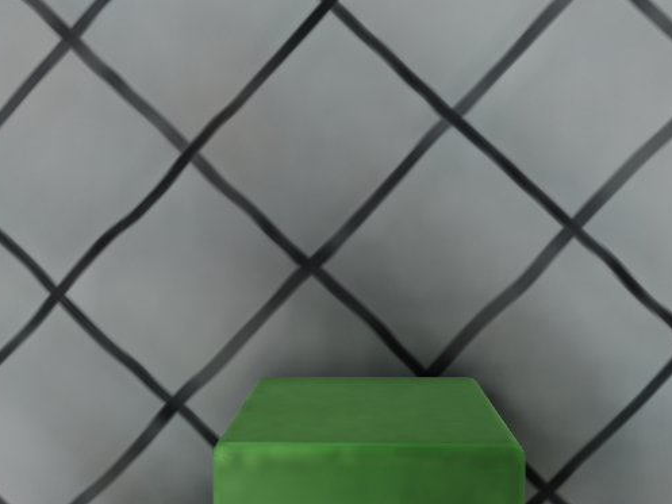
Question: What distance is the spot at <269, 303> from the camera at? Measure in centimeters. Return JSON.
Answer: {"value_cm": 16}

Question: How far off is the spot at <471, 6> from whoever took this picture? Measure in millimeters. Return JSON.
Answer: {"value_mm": 158}

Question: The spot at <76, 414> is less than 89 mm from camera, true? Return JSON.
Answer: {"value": false}

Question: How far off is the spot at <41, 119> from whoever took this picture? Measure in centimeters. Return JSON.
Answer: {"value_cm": 16}

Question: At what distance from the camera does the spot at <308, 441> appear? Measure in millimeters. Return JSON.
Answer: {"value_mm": 113}

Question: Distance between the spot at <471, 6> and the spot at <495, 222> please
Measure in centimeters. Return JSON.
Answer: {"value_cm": 5}

